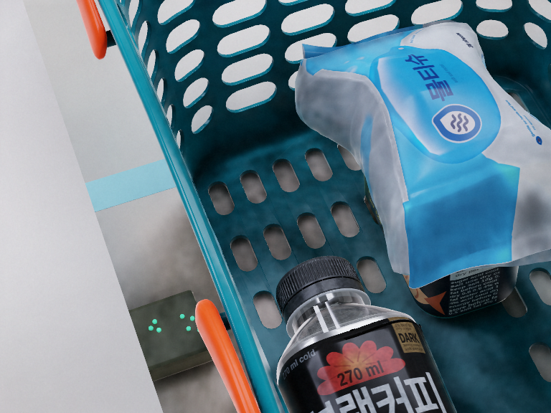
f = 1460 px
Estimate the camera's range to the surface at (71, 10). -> 832 mm
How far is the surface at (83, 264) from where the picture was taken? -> 544 mm
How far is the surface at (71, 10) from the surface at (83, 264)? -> 321 mm
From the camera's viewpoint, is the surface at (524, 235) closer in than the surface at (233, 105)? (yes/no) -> yes
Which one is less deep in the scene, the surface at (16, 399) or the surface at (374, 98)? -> the surface at (16, 399)
